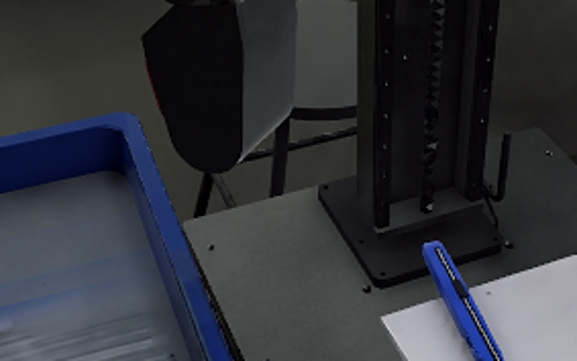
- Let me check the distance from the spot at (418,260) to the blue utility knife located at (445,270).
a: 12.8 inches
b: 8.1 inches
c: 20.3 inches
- c
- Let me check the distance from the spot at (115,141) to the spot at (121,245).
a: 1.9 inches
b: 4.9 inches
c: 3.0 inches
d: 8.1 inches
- b
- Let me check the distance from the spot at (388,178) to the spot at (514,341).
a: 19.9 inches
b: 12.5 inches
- a
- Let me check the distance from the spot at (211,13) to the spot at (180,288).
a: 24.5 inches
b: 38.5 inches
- a
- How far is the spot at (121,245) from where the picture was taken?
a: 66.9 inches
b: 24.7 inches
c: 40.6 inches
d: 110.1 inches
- c
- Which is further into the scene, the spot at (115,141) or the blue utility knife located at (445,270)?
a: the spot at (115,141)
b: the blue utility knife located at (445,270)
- a
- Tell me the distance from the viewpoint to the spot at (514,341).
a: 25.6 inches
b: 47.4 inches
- a
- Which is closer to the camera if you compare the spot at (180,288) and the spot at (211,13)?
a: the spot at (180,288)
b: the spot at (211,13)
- b
